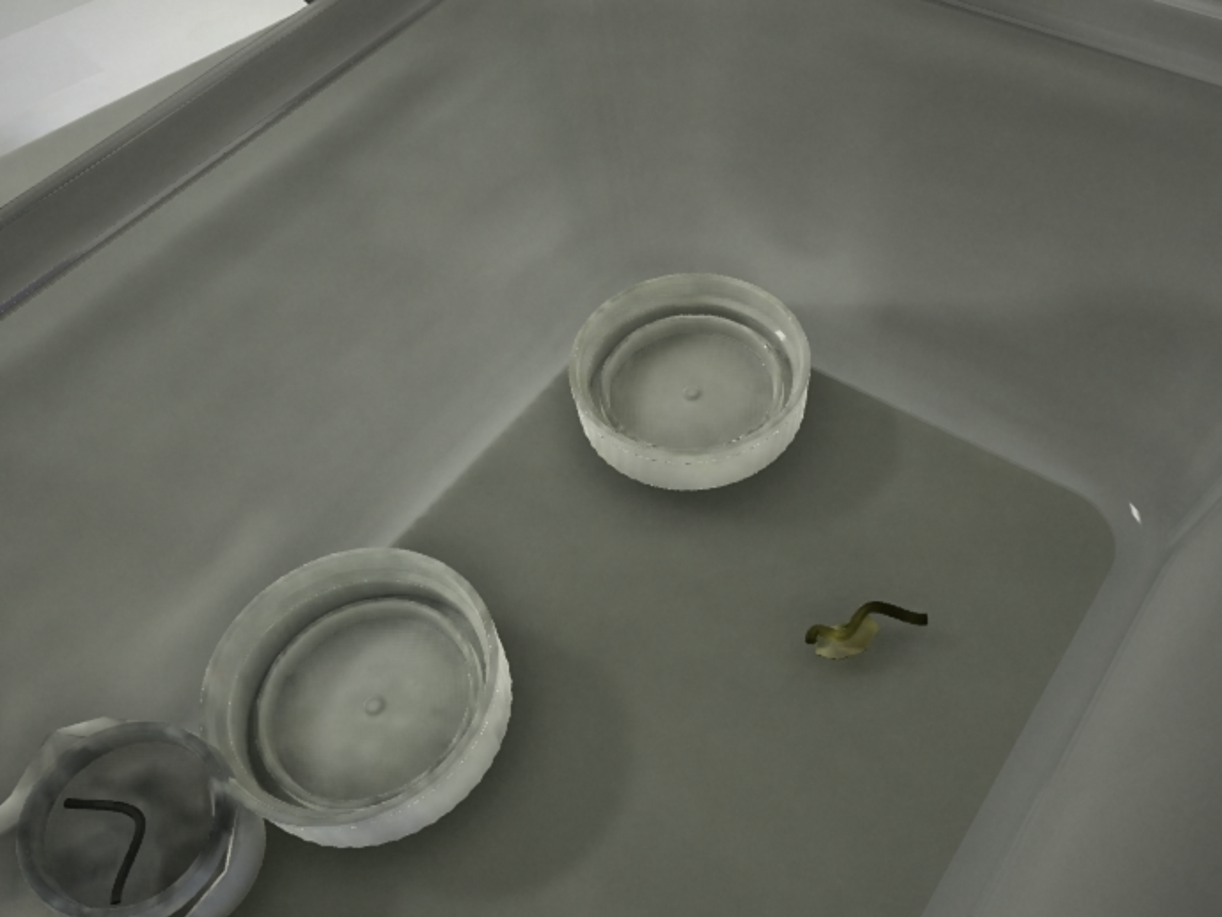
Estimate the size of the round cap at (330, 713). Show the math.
Real size: about 3.2 cm
Edge pixels: (232, 766), (494, 626)
Apparent size = sqrt((494 - 232)^2 + (766 - 626)^2) = 297 px
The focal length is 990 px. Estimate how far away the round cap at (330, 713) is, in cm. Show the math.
Distance = focal length * real size / apparent size = 990 * 3.2 / 297 = 10.7 cm
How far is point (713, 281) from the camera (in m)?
0.14
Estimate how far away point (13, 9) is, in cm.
50.2
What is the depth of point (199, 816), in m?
0.10
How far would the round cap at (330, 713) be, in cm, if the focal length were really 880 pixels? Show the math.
Distance = focal length * real size / apparent size = 880 * 3.2 / 297 = 9.5 cm
